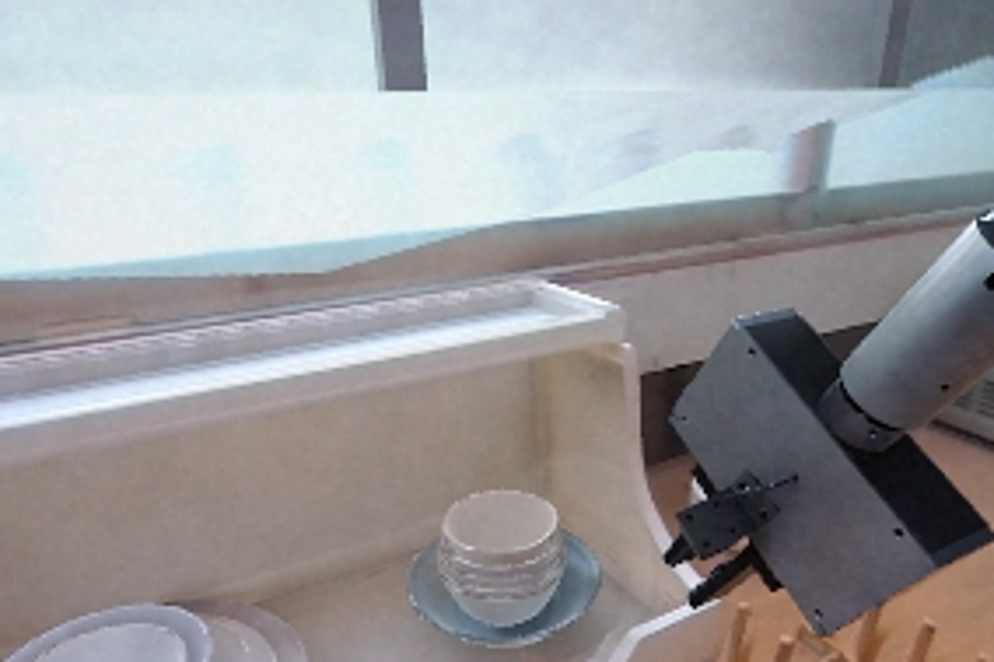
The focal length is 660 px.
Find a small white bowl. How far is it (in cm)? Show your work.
Position in the image: (523, 534)
Opposite edges: (441, 528), (555, 528)
Apparent size = 555 - 441 = 114 px
Real size ≈ 9.7 cm
Distance from the camera = focal length × real size / apparent size = 660 × 9.7 / 114 = 56.2 cm
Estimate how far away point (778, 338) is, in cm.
33.2
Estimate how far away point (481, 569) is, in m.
0.52
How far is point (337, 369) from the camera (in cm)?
46.0
